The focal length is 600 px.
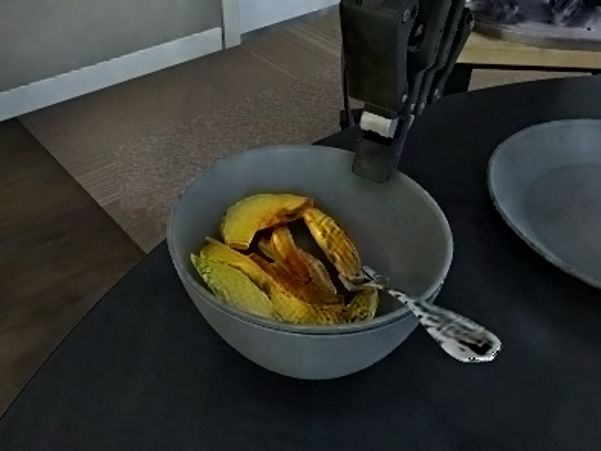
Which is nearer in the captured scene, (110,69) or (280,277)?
(280,277)

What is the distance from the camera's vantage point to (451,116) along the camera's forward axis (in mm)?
524

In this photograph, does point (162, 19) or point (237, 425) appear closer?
point (237, 425)

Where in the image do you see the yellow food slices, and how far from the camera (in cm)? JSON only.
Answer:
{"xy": [309, 300], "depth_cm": 30.7}

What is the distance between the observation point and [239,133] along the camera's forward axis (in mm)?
1903

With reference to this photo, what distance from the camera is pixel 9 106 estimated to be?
192.7 cm

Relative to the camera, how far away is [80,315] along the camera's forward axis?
4.355 feet

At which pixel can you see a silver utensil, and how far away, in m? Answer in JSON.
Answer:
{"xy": [448, 332], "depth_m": 0.219}

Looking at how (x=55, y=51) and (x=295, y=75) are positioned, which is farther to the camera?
(x=295, y=75)

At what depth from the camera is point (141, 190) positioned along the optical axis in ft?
5.492

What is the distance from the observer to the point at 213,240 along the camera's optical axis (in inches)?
12.49

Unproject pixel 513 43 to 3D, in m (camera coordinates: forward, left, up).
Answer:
(0.699, -0.246, 0.210)

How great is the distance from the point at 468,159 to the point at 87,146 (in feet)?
5.184

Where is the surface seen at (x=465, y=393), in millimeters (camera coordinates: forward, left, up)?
(311, -86, -88)

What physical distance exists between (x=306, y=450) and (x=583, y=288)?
0.204 m

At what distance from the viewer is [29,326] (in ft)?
4.272

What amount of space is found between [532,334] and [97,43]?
1984 mm

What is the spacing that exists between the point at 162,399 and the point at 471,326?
167 millimetres

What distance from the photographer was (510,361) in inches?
12.86
